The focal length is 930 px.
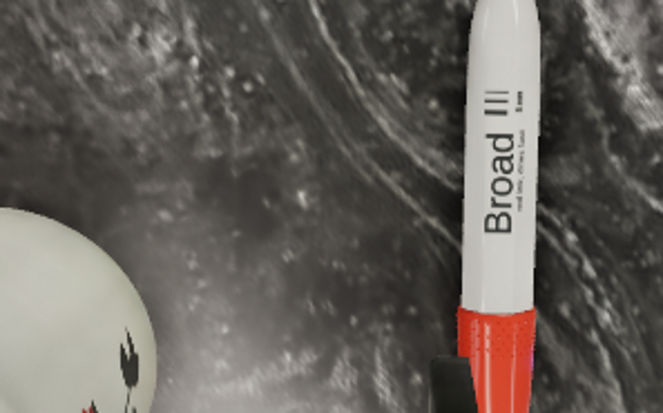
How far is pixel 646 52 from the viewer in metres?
0.25

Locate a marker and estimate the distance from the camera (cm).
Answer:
(489,72), 24.2 cm

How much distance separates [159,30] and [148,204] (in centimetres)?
4.8

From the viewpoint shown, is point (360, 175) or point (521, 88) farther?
point (360, 175)

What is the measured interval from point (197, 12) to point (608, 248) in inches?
5.23

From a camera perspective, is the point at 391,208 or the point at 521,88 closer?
the point at 521,88

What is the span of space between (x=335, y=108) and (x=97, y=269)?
0.251 ft

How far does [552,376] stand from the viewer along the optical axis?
272mm

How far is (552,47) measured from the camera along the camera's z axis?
0.25 m

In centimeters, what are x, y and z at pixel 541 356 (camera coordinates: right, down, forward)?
(6.2, 4.4, 27.1)

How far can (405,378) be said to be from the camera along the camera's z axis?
0.27m

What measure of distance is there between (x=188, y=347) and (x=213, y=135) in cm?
6.2

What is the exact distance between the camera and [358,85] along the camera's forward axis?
10.16 inches

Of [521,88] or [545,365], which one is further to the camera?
[545,365]

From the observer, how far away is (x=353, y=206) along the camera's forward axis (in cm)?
26.5

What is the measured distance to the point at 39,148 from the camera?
0.27 meters

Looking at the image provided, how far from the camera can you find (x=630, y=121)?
10.06 inches

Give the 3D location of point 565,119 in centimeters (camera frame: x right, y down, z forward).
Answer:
(6.6, -2.4, 25.6)
